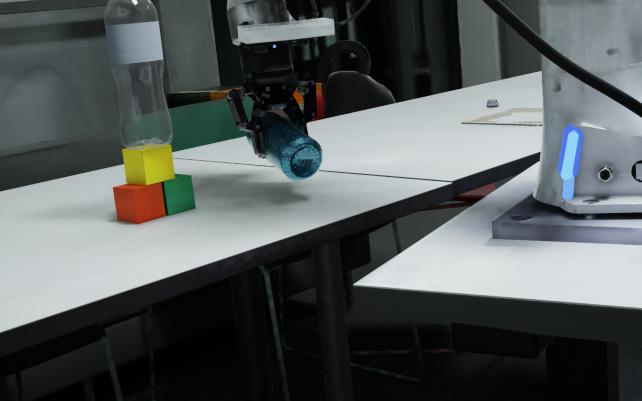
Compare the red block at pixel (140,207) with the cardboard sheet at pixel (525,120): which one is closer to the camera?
red block
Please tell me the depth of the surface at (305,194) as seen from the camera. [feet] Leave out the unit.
4.5
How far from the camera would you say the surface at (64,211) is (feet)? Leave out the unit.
4.7
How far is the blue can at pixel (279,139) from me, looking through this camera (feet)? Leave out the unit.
4.3
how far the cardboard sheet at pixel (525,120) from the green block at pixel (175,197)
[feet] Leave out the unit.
2.8
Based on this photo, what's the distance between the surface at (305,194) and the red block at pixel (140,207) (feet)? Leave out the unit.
0.8
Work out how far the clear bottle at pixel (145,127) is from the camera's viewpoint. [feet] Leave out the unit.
4.2
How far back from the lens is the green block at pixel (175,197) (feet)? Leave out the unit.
4.3
